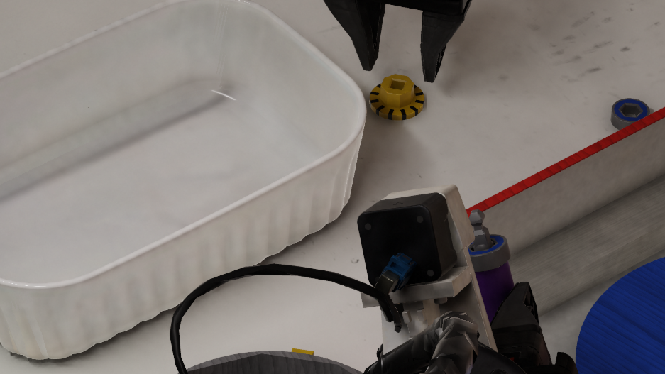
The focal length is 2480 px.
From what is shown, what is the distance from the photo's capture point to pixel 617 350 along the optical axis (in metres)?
1.248

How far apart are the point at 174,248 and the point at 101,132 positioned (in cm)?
16.5

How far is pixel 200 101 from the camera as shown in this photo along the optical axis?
1.433m

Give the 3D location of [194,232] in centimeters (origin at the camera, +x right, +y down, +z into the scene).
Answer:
(-7.0, 2.3, 126.5)

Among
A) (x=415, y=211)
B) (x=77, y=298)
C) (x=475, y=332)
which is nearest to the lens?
(x=475, y=332)

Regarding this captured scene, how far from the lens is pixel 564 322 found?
1301mm

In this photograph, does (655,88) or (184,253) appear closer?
(184,253)

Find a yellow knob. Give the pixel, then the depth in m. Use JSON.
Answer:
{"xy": [393, 101], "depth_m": 1.427}

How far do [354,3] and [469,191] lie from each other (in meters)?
0.123

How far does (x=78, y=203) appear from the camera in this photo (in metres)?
1.370

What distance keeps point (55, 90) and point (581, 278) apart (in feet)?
1.020

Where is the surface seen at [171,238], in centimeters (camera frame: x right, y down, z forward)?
(-8.2, 2.6, 125.6)

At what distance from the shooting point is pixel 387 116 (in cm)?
142.6

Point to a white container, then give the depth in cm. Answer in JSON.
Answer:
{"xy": [137, 150], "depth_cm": 140.3}

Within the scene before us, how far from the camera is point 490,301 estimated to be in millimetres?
1101

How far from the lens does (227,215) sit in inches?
50.14

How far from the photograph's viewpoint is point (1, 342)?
4.195ft

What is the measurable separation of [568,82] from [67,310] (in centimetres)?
36.4

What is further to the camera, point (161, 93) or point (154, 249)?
point (161, 93)
